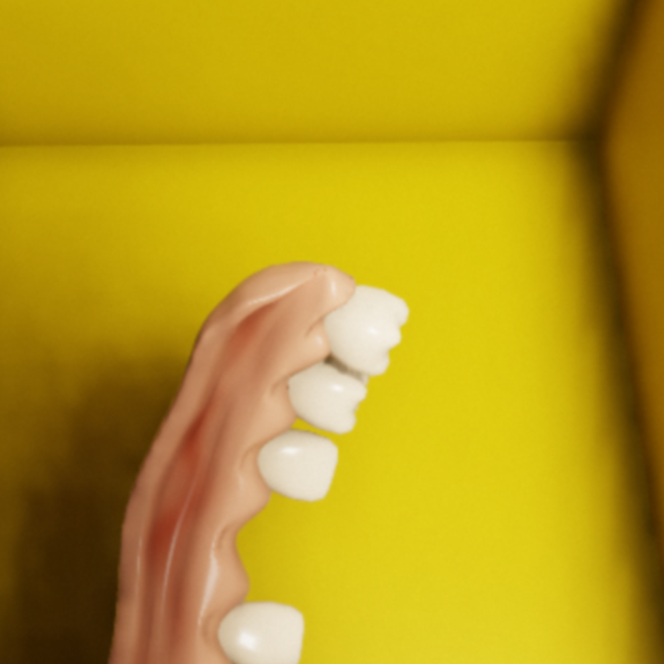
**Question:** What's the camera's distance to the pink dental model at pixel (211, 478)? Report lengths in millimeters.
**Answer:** 111 millimeters.

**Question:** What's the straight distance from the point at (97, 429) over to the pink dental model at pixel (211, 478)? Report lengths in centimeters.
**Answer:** 6.5 centimeters.

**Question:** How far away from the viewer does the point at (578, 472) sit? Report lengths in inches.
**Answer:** 6.7 inches.

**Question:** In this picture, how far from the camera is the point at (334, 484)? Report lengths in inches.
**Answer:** 6.6 inches.

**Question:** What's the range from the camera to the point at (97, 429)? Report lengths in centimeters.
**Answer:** 17.2 centimeters.

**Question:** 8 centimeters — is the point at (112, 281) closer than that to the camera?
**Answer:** No.

